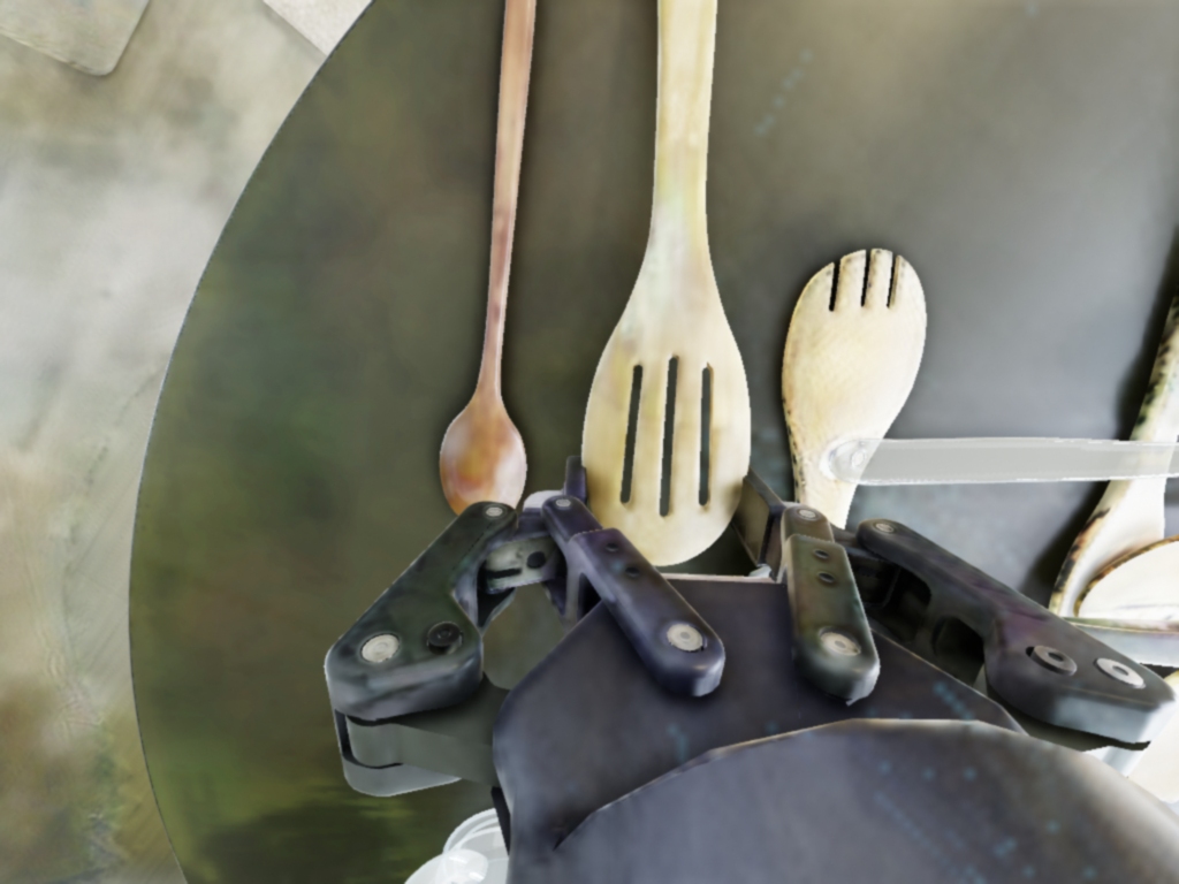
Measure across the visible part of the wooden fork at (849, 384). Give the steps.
Real size ≈ 6.1 cm
Endpoints: (782, 362), (904, 402)
Size in pixels = √((904 − 782)² + (402 − 362)²) = 128 px
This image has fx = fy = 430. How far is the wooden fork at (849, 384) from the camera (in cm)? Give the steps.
Distance = focal length × real size ÷ size in pixels = 430 × 6.1 ÷ 128 = 20.5 cm
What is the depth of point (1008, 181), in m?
0.187
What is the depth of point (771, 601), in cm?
9.0
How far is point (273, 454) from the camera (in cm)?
21.3
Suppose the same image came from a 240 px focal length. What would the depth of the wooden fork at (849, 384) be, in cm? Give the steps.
Distance = focal length × real size ÷ size in pixels = 240 × 6.1 ÷ 128 = 11.4 cm
